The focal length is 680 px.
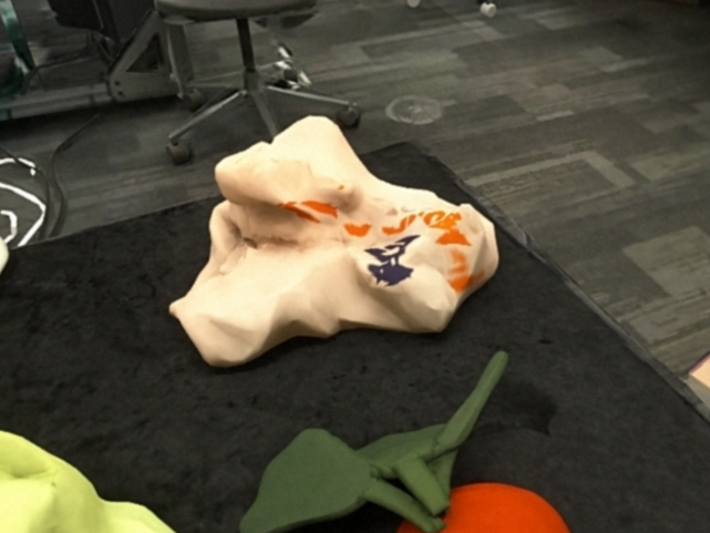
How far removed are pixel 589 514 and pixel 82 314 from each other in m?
0.347

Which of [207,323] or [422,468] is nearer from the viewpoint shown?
[422,468]

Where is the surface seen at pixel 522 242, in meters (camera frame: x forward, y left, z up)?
(0.516, -0.130, 0.019)

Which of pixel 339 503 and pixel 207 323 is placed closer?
pixel 339 503

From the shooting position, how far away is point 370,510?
13.72 inches

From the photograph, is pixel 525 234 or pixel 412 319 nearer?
pixel 412 319

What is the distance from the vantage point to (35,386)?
42.6 centimetres

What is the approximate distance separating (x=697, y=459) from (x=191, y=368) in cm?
30.4

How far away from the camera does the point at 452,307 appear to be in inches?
16.25

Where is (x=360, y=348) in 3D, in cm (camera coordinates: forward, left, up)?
(43.7, -0.4, -5.3)

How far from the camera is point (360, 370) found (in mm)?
422

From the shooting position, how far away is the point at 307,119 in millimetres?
454

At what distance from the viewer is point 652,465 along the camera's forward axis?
0.358 meters

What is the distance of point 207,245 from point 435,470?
291 millimetres

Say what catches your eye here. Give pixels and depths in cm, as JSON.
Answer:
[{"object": "peach shirt", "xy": [304, 209], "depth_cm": 42.3}]

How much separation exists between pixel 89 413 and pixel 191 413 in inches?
2.35

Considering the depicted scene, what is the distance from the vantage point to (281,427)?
0.392m

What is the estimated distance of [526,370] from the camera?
41.5 centimetres
